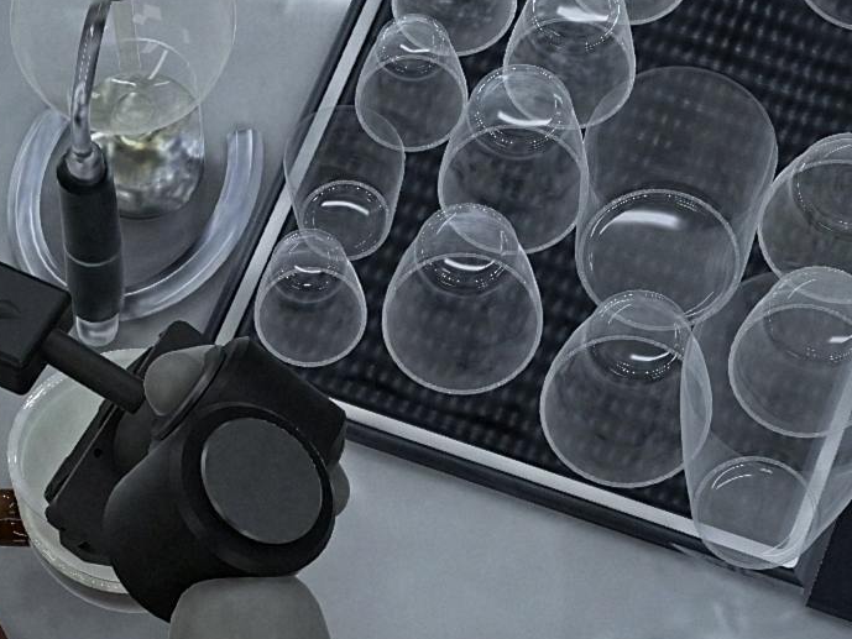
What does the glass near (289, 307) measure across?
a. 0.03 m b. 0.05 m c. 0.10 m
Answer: b
